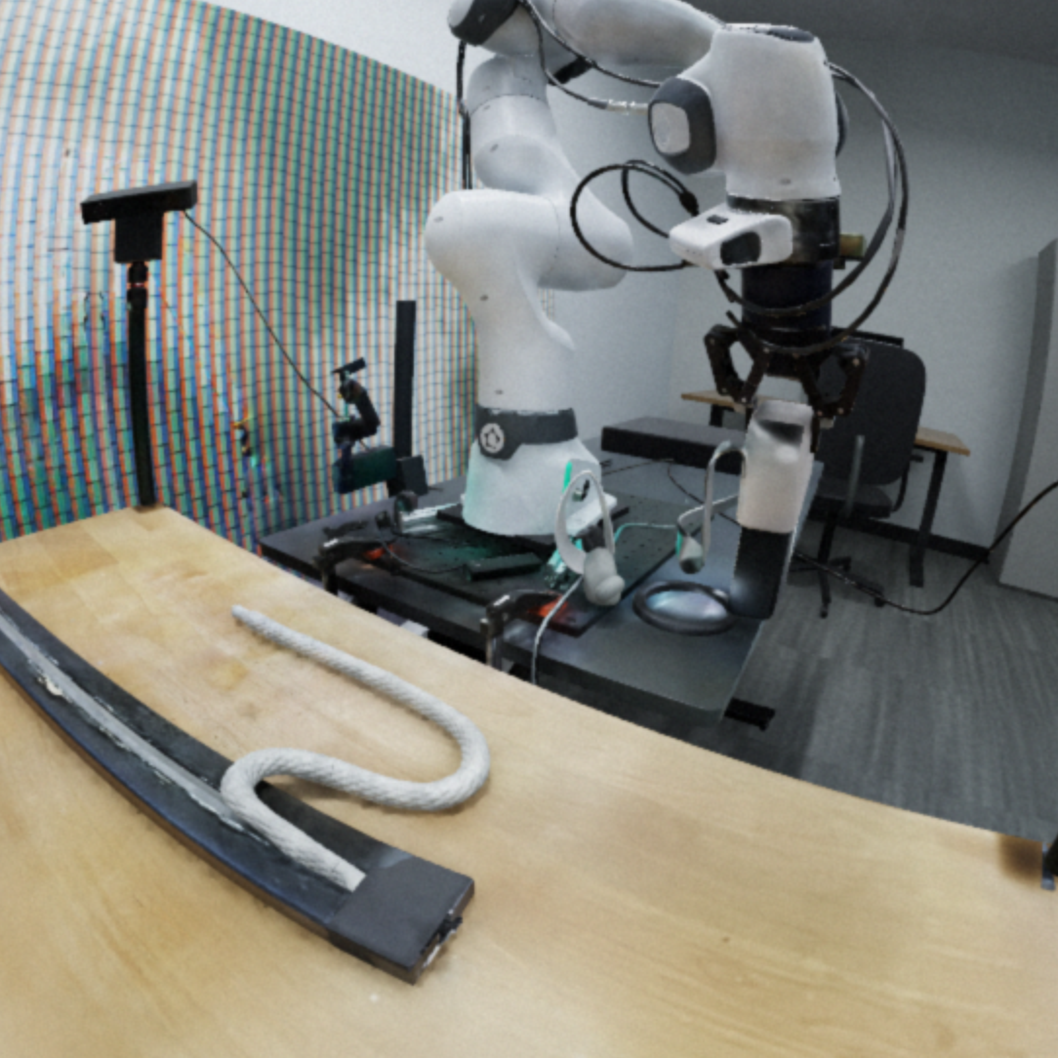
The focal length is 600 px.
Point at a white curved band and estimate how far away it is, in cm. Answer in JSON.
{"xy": [596, 539], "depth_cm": 58.3}
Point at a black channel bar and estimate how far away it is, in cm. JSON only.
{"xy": [408, 889], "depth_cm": 25.7}
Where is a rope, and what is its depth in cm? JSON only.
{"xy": [471, 770], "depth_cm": 35.1}
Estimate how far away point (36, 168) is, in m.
0.678
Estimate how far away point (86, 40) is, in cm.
65.2
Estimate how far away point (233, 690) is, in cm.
42.2
